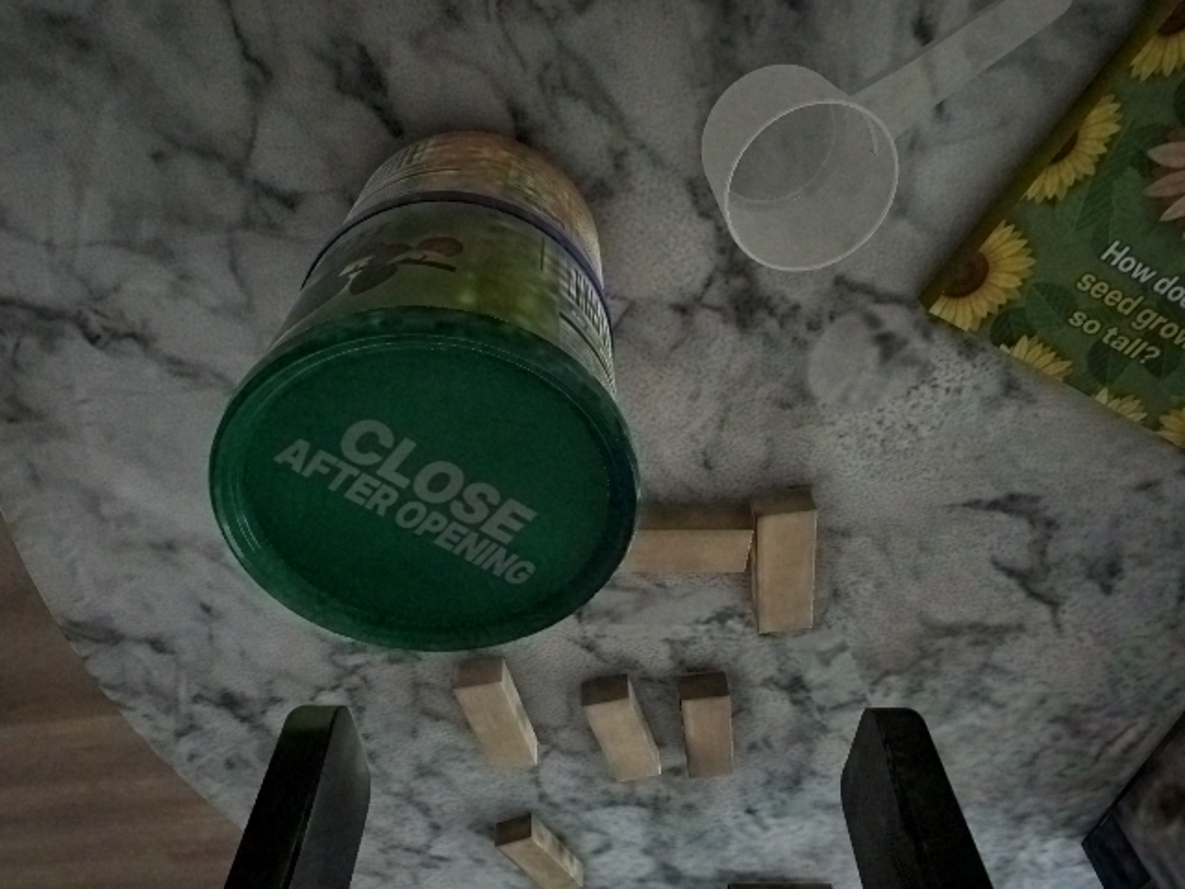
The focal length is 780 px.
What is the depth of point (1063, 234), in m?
0.258
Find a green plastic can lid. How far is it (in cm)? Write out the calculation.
Pixel: (369, 493)
Edge pixels: (207, 478), (640, 478)
Size in pixels = 640 - 207 = 433 px
Physical size ≈ 8.5 cm
Distance from the camera = focal length × physical size / size in pixels = 780 × 8.5 / 433 = 15.3 cm
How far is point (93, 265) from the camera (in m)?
0.265
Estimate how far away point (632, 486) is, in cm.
15.9
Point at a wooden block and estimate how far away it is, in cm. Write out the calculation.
Pixel: (697, 699)
Edge pixels: (683, 727), (730, 722)
Size in pixels = √((730 - 683)² + (727 - 722)²) = 47 px
Physical size ≈ 2.5 cm
Distance from the camera = focal length × physical size / size in pixels = 780 × 2.5 / 47 = 41.5 cm
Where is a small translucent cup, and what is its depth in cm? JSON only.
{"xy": [767, 206], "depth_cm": 25.9}
